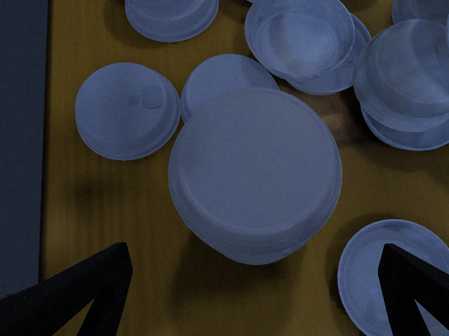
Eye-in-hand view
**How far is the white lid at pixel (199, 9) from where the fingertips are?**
9.7 in from the fingertips.

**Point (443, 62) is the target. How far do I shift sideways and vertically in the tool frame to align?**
The alignment correction needed for point (443, 62) in the gripper's own frame is 5.2 in to the right and 1.6 in up.

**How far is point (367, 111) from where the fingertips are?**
7.0 in from the fingertips.

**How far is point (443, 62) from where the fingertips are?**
8.2 in from the fingertips.

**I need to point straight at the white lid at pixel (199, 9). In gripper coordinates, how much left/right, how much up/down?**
It's 1.9 in to the left and 2.8 in up.

